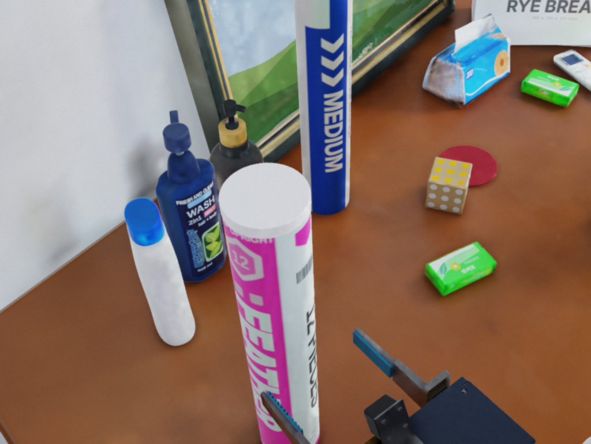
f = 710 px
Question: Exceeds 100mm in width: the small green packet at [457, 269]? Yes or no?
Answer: No.

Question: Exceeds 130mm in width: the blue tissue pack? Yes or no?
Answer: No.

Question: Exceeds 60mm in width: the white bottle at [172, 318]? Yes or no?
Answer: No.

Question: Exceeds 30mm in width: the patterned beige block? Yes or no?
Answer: Yes.

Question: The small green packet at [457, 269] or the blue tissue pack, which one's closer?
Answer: small green packet

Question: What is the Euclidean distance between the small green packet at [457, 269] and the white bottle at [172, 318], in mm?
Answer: 378

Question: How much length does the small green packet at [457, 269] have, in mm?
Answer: 88

